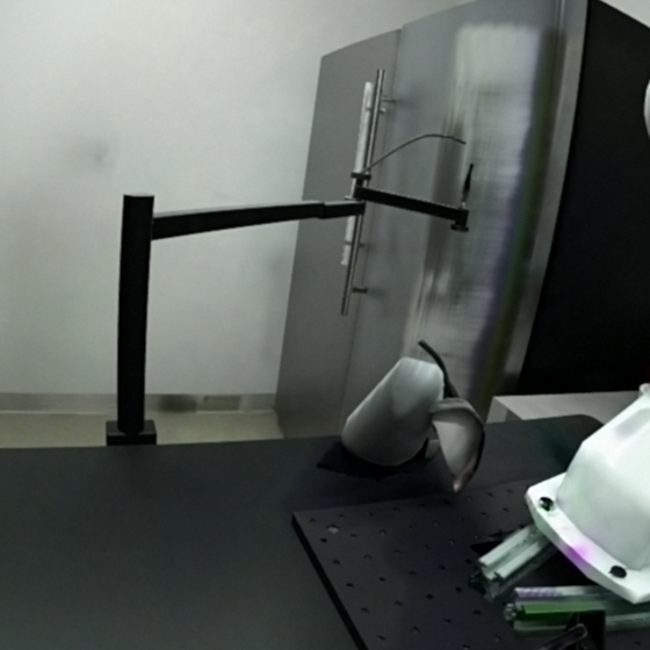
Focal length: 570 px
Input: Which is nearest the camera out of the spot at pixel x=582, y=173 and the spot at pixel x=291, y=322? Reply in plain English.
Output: Of the spot at pixel x=582, y=173 and the spot at pixel x=291, y=322, the lower depth value goes to the spot at pixel x=582, y=173.
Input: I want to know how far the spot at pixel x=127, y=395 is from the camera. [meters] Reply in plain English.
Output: The z-distance from the camera to the spot at pixel x=127, y=395 is 0.500 meters.
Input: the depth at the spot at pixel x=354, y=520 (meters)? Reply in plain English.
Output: The spot at pixel x=354, y=520 is at a depth of 0.439 meters.
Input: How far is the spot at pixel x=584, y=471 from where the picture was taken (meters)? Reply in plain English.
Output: The camera sees the spot at pixel x=584, y=471 at a depth of 0.385 meters.
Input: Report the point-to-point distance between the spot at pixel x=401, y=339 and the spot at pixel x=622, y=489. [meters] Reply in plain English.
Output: distance from the spot at pixel x=401, y=339 to the spot at pixel x=622, y=489 is roughly 1.214 meters
